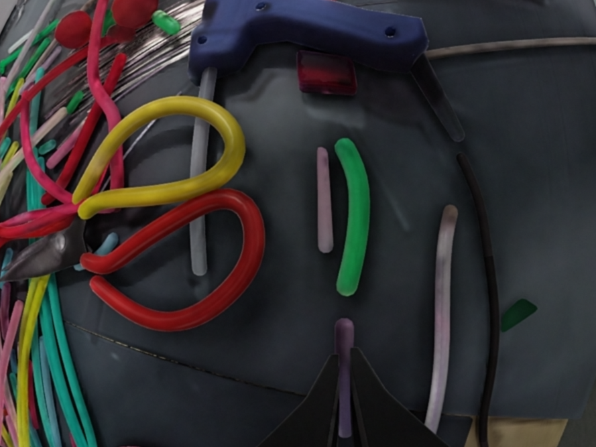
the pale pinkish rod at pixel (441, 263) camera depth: 12.3 cm
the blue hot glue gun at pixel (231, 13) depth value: 12.4 cm
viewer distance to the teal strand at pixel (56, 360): 15.1 cm
